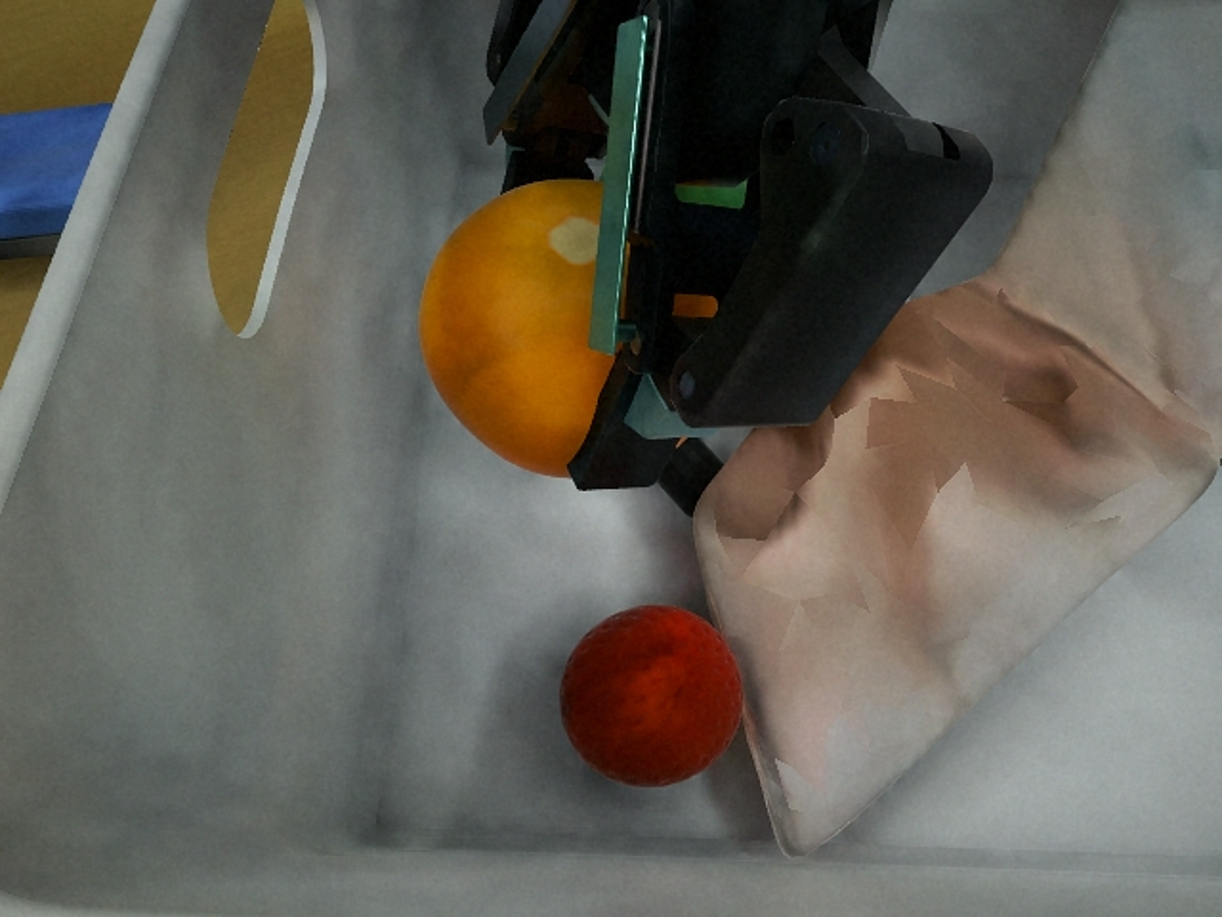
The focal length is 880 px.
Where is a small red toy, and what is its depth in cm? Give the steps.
Position in the image: (634, 713)
Opposite edges: (559, 695), (742, 695)
Size in pixels = 742 − 559 = 183 px
True size ≈ 4.4 cm
Distance = focal length × true size ÷ size in pixels = 880 × 4.4 ÷ 183 = 21.2 cm
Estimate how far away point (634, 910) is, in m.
0.105
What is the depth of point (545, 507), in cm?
27.4
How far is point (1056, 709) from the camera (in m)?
0.248
